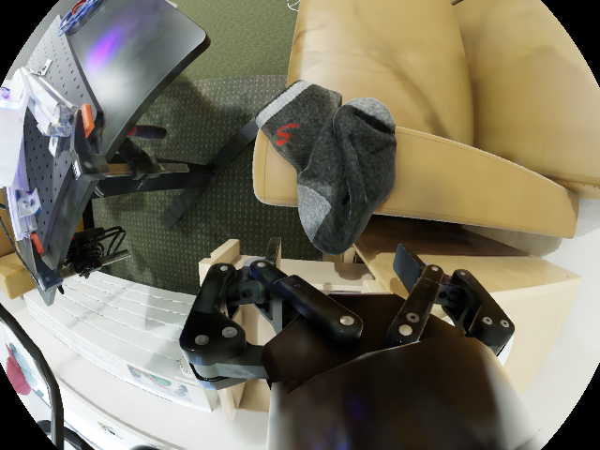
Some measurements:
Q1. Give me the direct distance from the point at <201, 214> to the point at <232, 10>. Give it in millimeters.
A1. 1080 mm

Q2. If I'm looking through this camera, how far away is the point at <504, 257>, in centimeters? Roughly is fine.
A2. 37 cm, roughly.

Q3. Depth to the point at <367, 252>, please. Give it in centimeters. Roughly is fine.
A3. About 38 cm from the camera.

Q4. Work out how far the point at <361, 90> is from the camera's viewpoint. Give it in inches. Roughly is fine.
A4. Roughly 16 in.

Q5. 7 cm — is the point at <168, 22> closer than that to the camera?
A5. No.

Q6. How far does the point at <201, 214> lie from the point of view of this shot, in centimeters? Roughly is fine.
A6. I'd say 94 cm.

